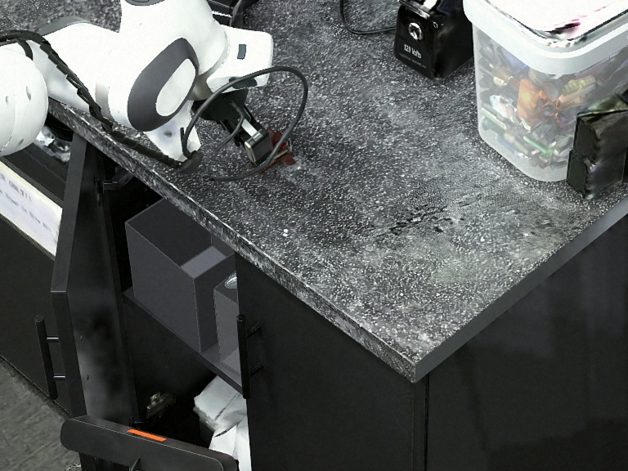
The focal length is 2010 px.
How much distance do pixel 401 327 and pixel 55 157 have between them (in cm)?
71.0

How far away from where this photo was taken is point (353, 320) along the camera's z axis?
234.5 cm

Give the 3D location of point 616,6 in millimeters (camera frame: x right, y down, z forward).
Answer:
(349, -265, 2322)

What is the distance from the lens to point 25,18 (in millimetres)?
2738

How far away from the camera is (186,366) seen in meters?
3.123

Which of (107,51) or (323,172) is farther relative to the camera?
(323,172)

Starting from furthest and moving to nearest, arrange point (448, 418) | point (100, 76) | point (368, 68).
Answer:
point (368, 68) → point (448, 418) → point (100, 76)

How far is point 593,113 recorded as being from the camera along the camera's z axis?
2405 mm

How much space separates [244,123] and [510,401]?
52.0 centimetres

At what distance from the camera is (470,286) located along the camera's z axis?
2376 millimetres

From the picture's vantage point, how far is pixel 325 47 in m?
2.680

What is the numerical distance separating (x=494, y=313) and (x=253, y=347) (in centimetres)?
37.8

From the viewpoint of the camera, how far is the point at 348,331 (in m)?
2.368

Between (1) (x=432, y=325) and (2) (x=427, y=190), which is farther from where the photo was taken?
(2) (x=427, y=190)

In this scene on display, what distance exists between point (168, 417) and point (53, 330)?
230 millimetres

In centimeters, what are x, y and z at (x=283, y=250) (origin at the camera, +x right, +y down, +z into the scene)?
(-3.7, 1.8, 242.4)

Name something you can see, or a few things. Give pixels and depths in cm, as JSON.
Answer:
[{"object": "open black cabinet door", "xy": [77, 242], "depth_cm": 252.9}]

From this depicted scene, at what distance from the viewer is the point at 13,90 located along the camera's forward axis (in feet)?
6.551
